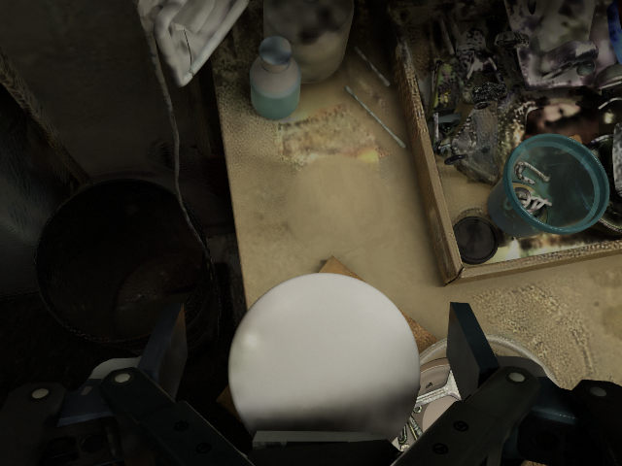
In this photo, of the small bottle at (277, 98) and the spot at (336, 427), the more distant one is the small bottle at (277, 98).
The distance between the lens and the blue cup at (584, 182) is 18 inches.
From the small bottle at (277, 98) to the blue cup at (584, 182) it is 10 inches.
